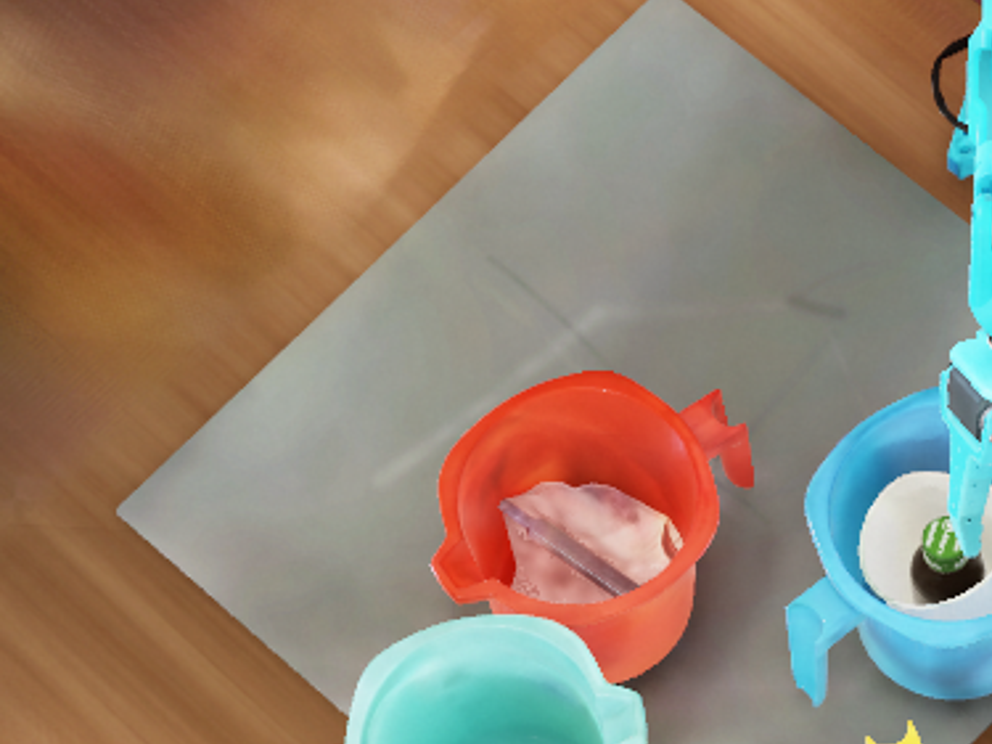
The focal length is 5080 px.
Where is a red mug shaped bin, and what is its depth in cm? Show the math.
Location: (527, 427)
Opposite edges: (460, 438), (703, 555)
Apparent size = √((703 − 460)² + (555 − 438)²) = 270 px
True size ≈ 13.1 cm
Distance = focal length × true size ÷ apparent size = 5080 × 13.1 ÷ 270 = 246.5 cm
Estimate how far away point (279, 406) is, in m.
2.526
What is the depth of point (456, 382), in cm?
252.7
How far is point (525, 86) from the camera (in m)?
2.604
